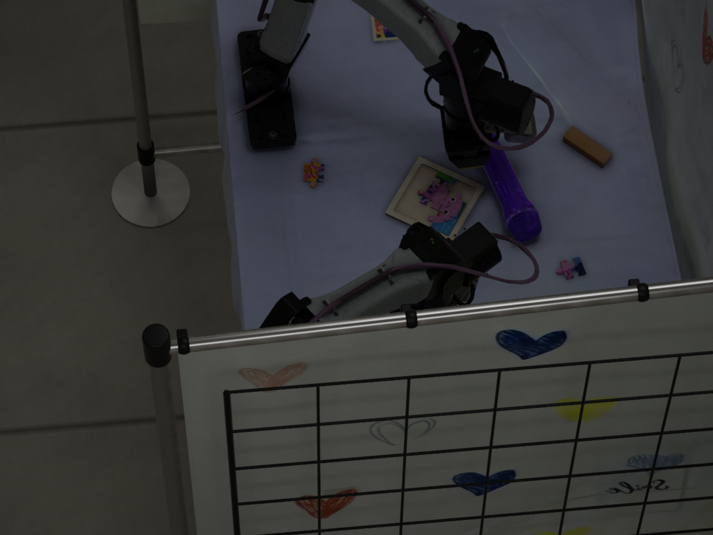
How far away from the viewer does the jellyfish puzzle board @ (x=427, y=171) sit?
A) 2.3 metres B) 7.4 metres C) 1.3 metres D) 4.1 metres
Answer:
D) 4.1 metres
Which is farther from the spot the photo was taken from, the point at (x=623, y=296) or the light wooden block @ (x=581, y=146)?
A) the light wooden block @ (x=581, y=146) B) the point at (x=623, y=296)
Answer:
A) the light wooden block @ (x=581, y=146)
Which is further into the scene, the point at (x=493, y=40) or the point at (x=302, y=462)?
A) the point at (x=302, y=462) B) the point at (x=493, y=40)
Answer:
B) the point at (x=493, y=40)
